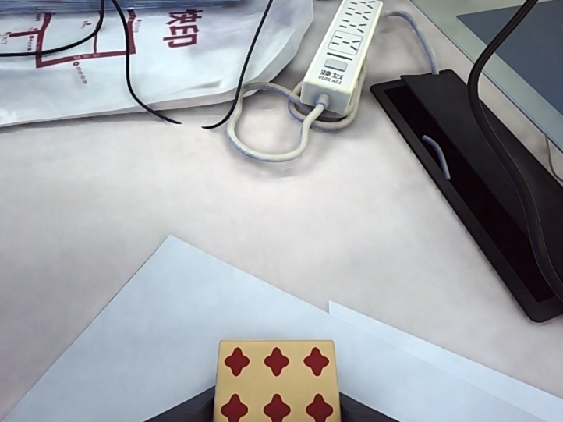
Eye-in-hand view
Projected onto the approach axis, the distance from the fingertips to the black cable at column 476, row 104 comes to 5.8 centimeters.
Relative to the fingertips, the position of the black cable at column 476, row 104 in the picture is higher.
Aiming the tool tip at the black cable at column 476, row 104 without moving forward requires 15.4 centimeters to the right and 18.2 centimeters up.
